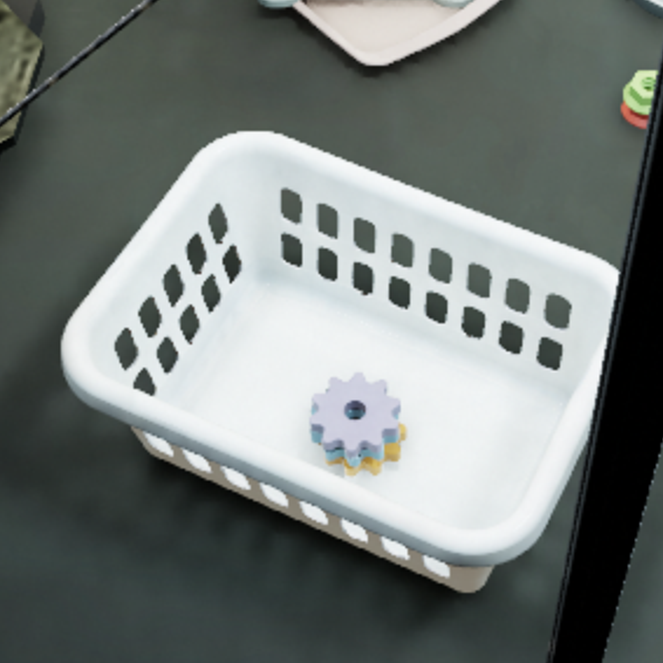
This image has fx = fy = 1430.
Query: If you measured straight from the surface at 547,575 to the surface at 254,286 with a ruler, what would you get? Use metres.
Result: I'd say 0.266 m.
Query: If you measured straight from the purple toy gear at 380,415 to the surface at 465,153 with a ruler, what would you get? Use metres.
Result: I'd say 0.241 m.
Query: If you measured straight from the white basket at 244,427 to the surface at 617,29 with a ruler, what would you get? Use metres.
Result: I'd say 0.426 m.
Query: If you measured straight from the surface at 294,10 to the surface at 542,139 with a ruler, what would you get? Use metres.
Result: I'd say 0.217 m.
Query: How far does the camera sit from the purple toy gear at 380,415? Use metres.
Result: It's roughly 0.830 m from the lens.
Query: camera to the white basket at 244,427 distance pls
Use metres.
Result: Around 0.865 m.
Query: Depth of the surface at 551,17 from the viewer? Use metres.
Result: Estimated at 1.059 m.
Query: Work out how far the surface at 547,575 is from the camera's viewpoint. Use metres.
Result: The surface at 547,575 sits about 0.806 m away.
